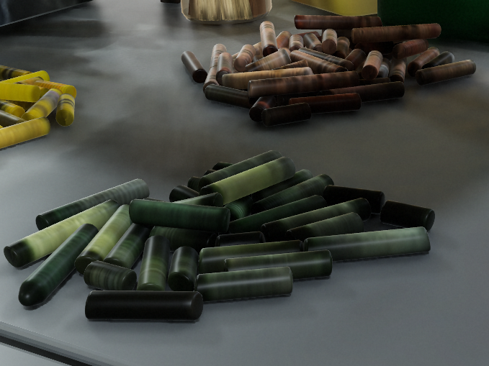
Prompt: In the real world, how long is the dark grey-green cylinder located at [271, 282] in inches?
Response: 1.1

